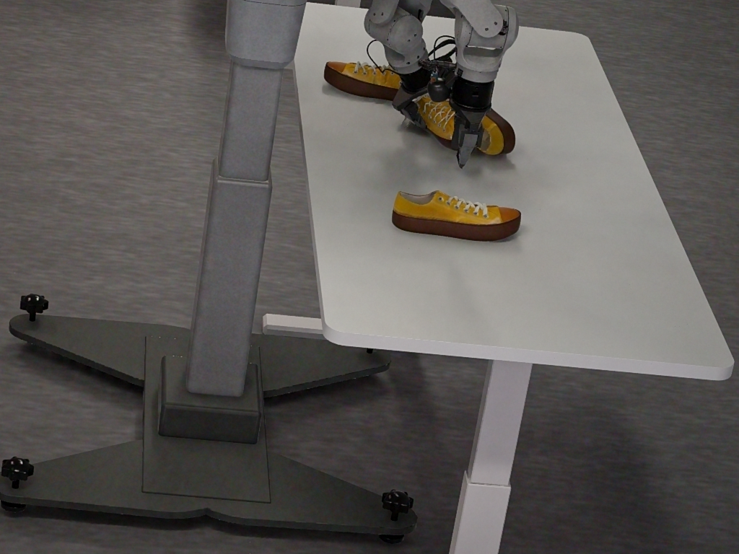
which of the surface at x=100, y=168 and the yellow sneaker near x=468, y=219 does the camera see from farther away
The surface at x=100, y=168.
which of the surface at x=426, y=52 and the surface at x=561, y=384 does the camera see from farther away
The surface at x=561, y=384.
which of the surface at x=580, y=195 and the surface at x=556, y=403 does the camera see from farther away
The surface at x=556, y=403.
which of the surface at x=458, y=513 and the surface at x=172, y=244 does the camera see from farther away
The surface at x=172, y=244.
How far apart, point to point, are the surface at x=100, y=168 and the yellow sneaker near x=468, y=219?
7.0ft.
